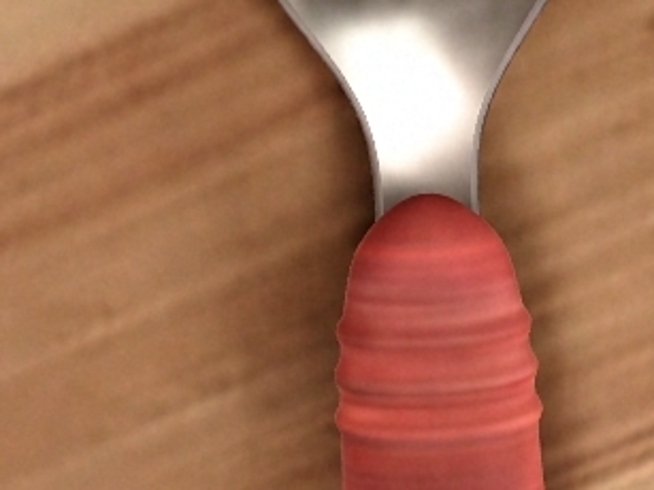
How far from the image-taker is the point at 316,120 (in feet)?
0.48

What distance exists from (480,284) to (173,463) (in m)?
0.04

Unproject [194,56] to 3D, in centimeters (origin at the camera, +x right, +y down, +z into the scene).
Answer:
(-1.2, -1.7, 14.5)

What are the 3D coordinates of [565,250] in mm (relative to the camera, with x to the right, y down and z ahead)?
(23, 0, 145)

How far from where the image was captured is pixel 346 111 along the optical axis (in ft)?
0.47

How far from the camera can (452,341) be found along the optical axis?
134 mm

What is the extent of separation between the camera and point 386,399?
0.444ft

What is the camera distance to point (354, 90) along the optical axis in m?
0.14

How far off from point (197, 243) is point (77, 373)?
1.8 cm

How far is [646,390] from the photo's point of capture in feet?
0.48

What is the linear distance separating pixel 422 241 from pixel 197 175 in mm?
25

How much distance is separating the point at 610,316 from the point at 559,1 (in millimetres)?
31

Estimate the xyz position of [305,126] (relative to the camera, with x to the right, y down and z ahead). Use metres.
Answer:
(-0.002, -0.011, 0.145)

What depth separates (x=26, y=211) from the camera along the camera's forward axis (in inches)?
5.95

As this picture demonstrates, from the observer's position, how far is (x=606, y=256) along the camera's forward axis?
5.68 inches

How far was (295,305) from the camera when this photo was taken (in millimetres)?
150

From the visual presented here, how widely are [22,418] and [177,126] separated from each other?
3.4cm

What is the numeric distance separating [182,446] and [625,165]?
0.05 m
